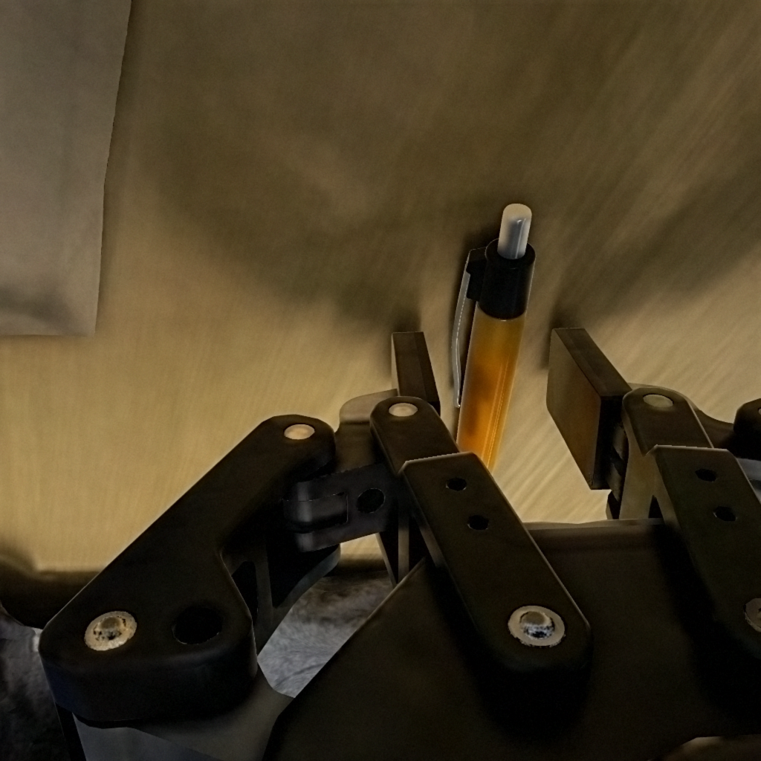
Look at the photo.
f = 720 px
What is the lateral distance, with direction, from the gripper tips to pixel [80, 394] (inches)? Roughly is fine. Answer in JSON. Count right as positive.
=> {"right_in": -4}
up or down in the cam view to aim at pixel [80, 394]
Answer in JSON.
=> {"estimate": "down"}
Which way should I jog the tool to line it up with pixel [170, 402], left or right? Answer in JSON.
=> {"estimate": "left"}
